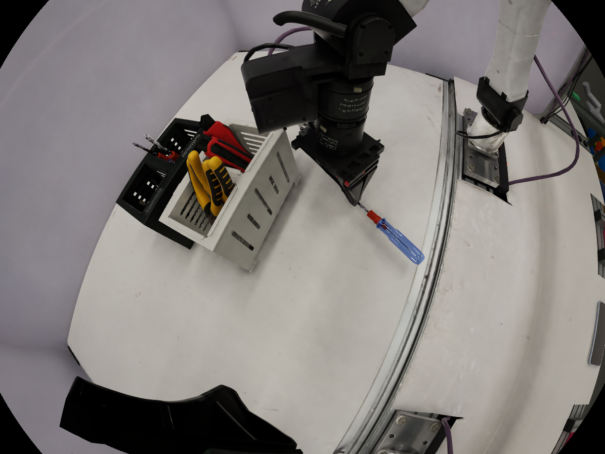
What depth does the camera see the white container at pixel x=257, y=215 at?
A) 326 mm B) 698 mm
A

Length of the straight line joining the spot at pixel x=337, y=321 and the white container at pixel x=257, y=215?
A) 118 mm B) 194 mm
B

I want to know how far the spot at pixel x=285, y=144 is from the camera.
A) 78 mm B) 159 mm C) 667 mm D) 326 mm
D

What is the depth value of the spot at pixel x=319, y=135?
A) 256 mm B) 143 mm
A

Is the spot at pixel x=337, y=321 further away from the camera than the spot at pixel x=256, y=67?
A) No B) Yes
B

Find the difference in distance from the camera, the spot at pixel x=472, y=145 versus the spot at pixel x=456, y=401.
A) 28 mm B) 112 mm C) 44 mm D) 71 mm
B

